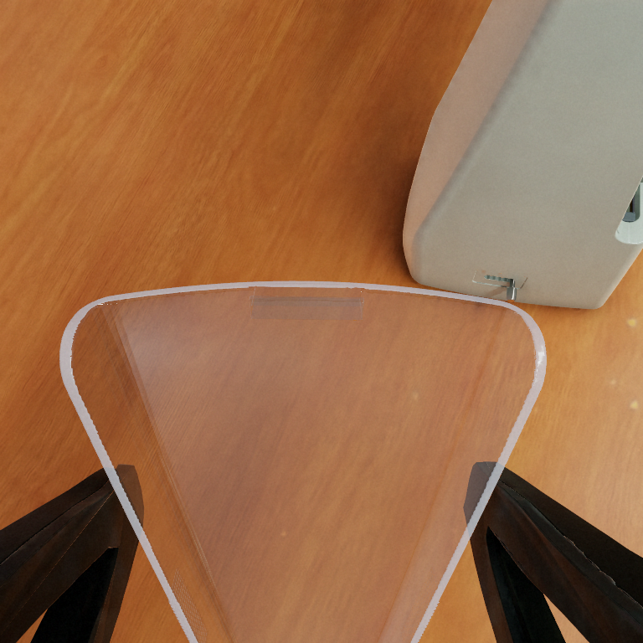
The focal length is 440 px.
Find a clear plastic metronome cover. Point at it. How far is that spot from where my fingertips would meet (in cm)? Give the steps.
Where the fingertips would meet: at (306, 491), depth ≈ 9.3 cm
Clear plastic metronome cover: at (238, 448), depth ≈ 9.4 cm
Ahead = object depth - fingertip depth = 9.4 - 9.3 = 0.1 cm
Right of the fingertips ≈ -1.5 cm
Down from the fingertips ≈ -0.9 cm
Total distance = √(ahead² + right² + down²) = √(0.1² + (-1.5)² + (-0.9)²) = 1.8 cm
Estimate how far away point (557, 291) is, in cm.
22.1
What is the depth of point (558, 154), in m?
0.146
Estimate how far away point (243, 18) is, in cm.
33.6
